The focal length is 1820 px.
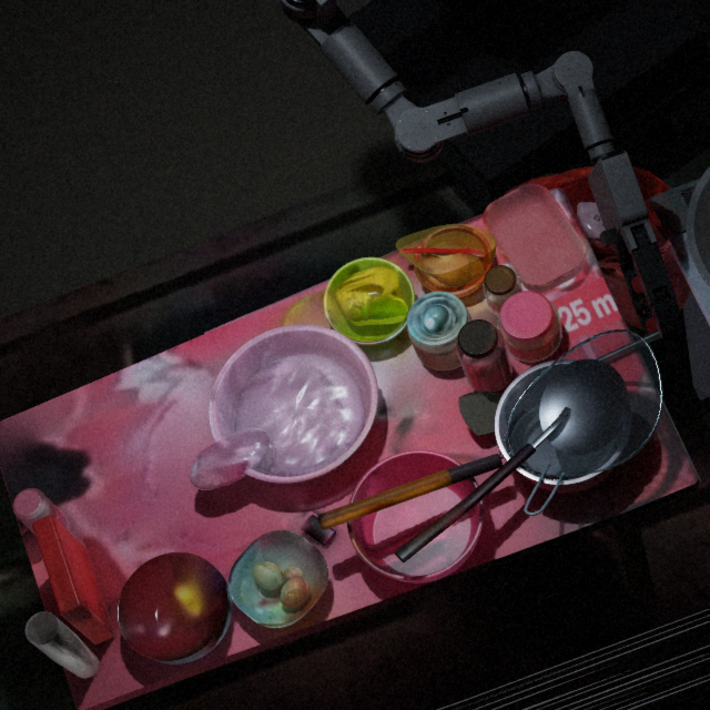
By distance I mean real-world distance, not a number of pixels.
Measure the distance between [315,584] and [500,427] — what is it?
1.254 feet

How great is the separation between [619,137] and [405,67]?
44.4cm

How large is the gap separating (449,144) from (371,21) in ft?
1.109

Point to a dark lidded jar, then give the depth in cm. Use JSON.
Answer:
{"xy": [496, 376], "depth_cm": 291.3}

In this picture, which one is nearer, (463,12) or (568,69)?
(568,69)

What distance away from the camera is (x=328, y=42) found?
3.069 metres

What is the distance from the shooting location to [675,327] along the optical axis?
2.859 m

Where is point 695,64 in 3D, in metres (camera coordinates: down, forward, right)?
(-0.566, 3.557, 0.663)

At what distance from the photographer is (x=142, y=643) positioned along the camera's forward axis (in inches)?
111.84

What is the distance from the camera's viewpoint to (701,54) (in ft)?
11.630

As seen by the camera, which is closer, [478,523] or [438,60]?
[478,523]

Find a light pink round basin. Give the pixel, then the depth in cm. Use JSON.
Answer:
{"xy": [233, 378], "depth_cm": 301.9}

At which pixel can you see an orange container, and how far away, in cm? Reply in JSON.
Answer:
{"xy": [469, 270], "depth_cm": 299.7}

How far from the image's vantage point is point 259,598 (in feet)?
9.471

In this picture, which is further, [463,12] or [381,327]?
[463,12]

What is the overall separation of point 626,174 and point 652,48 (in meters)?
0.710

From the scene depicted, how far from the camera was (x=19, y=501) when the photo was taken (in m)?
2.928

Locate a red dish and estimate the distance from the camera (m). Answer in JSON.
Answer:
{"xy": [161, 627], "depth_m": 2.873}

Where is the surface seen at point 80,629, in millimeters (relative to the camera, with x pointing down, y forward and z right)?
(428, 2843, -428)

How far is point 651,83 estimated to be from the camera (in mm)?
3651

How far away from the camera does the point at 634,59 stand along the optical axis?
3.491 m
